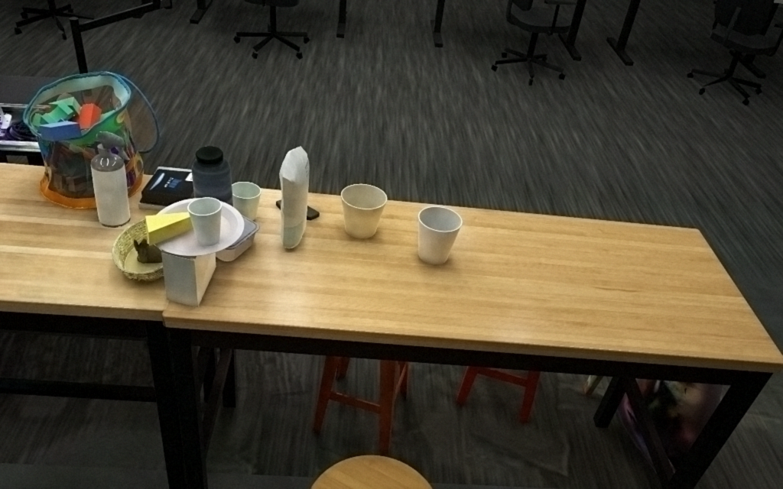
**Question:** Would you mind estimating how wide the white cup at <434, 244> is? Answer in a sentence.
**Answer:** The physical width of the white cup at <434, 244> comes out to 0.3 feet.

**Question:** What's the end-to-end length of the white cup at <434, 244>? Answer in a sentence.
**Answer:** The true length of the white cup at <434, 244>, not its pixel size, is 0.5 feet.

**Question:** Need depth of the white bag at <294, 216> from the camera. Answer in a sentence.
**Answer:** In camera coordinates, the white bag at <294, 216> has a depth of 5.7 feet.

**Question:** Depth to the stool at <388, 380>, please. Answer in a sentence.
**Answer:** The range from the camera to the stool at <388, 380> is 7.5 feet.

